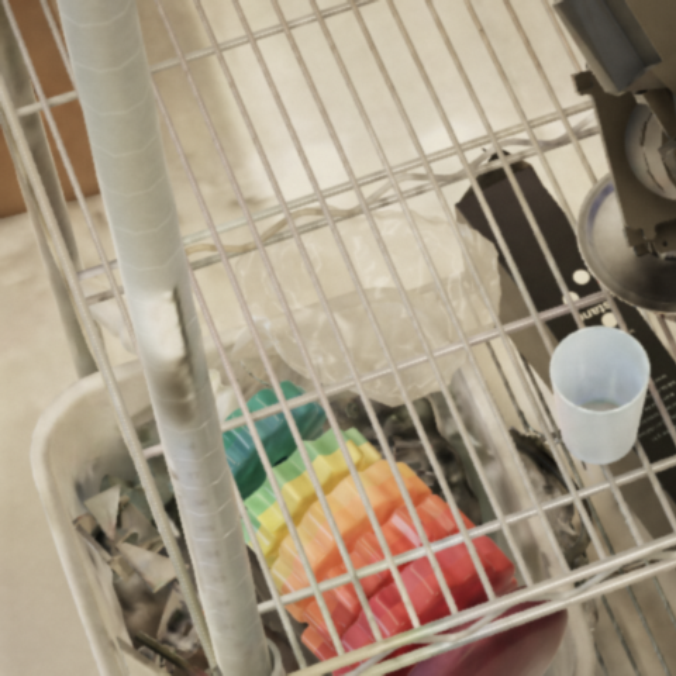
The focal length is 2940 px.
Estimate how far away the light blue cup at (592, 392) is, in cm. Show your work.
Actual span ≈ 4.6 cm
Edge pixels: (552, 385), (643, 403)
Apparent span = √((643 − 552)² + (403 − 385)²) = 93 px
Distance from the camera = focal length × actual span / apparent span = 2940 × 4.6 / 93 = 145.4 cm
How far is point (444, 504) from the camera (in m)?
1.893
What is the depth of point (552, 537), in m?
1.476
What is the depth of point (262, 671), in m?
1.424
